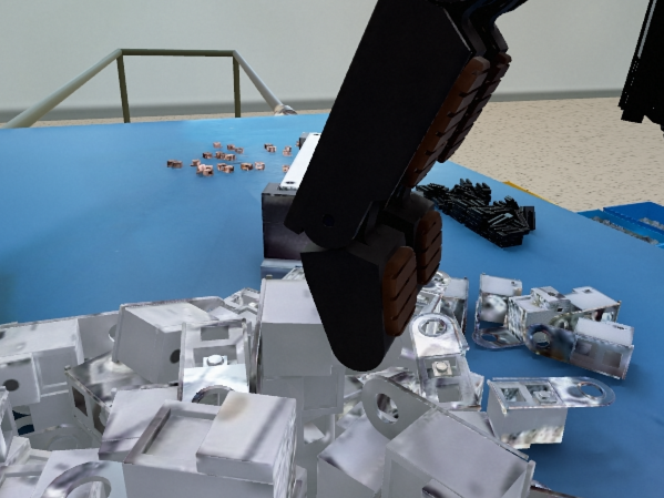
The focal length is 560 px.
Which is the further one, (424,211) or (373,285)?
(424,211)

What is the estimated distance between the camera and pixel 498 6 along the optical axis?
10.5 cm

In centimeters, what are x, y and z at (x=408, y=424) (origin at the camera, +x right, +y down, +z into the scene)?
(1.8, 4.2, 13.5)

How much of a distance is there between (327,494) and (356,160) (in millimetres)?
86

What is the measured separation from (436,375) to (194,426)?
115mm

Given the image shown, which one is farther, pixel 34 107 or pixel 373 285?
pixel 34 107

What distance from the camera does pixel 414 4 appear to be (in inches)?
3.35

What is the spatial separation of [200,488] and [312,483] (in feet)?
0.24

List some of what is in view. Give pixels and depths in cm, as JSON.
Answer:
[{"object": "white housing", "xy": [424, 461], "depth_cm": 11.2}]

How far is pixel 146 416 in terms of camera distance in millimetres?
127

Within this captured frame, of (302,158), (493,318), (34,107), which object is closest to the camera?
(493,318)

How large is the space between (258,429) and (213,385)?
48 millimetres

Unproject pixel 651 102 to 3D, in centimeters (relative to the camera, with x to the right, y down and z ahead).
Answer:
(6.9, -3.2, 12.2)

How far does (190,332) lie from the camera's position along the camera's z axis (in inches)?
6.12

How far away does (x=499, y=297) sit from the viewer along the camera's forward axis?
0.948 feet

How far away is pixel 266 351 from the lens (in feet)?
0.45

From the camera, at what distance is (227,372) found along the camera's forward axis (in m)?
0.14

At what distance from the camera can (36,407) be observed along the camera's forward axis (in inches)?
7.01
